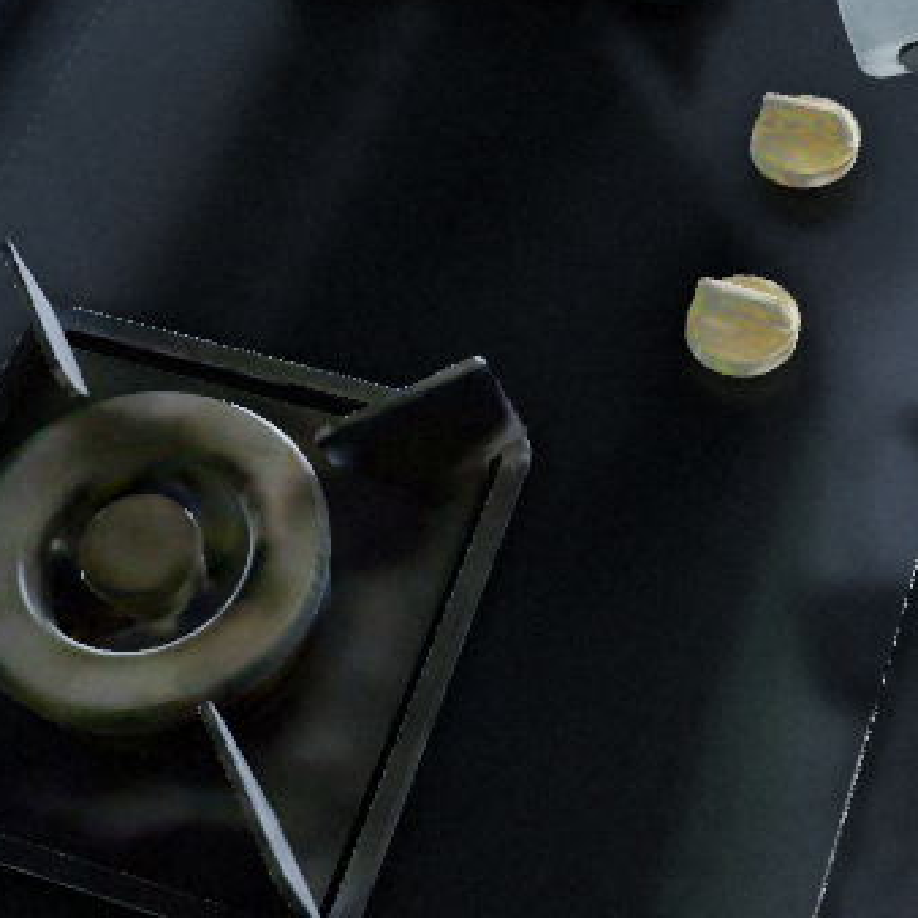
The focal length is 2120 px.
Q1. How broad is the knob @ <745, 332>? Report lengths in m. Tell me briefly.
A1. In reality, the knob @ <745, 332> is 0.041 metres wide.

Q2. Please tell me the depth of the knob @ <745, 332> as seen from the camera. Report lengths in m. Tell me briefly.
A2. The knob @ <745, 332> has a depth from the camera of 0.791 metres.

